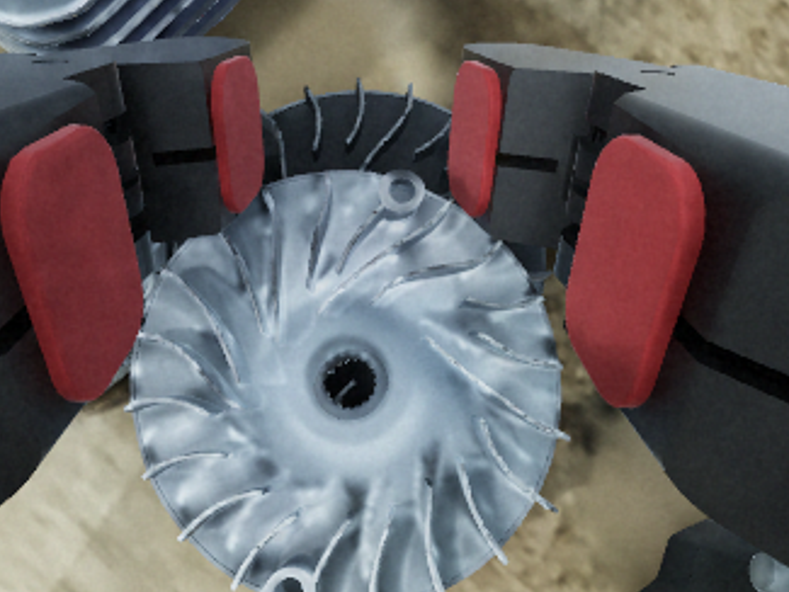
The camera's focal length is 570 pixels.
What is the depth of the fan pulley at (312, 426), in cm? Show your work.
Actual size ~ 12.2 cm
Edge pixels: (178, 526), (525, 271)
Size in the image = sqrt((525 - 178)**2 + (526 - 271)**2) = 431 px
Distance from the camera = focal length * actual size / size in the image = 570 * 12.2 / 431 = 16.1 cm
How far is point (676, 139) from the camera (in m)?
0.07
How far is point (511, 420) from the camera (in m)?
0.16
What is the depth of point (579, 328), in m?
0.09
